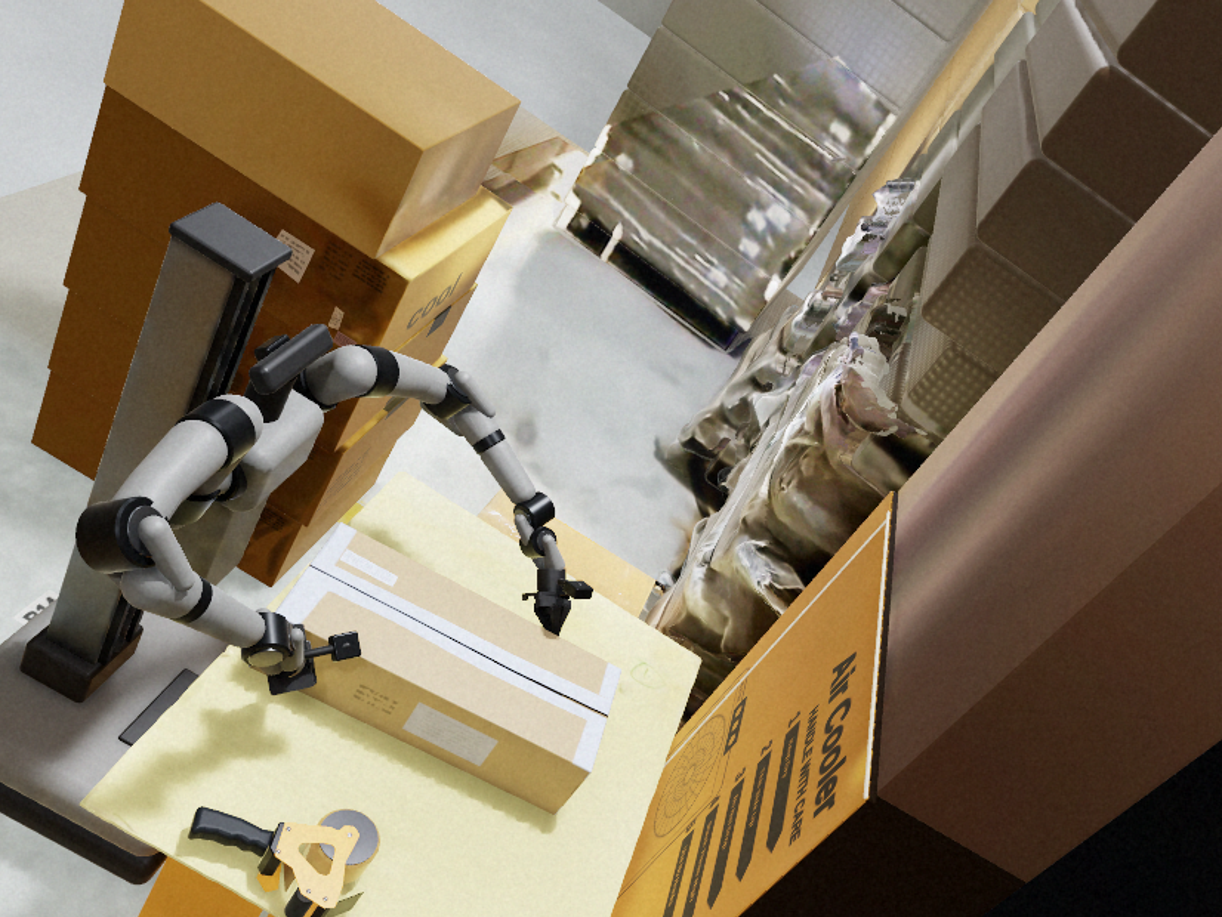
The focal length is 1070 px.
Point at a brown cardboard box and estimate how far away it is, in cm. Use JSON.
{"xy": [493, 715], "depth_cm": 184.7}
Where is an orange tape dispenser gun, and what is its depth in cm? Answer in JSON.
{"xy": [332, 846], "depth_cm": 162.0}
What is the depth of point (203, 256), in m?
1.49
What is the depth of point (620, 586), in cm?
304.3
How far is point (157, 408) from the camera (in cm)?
164.3
